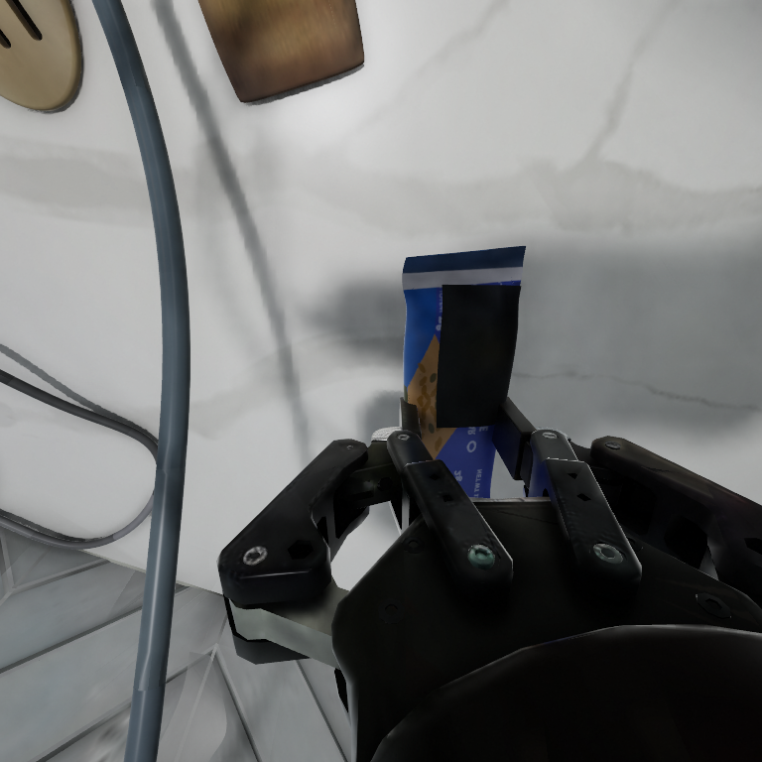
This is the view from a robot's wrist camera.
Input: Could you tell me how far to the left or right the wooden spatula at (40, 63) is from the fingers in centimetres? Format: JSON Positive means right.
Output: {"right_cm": -17}
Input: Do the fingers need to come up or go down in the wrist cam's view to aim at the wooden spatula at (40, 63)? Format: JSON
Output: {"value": "up"}
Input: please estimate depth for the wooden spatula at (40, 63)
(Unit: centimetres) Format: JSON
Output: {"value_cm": 15}
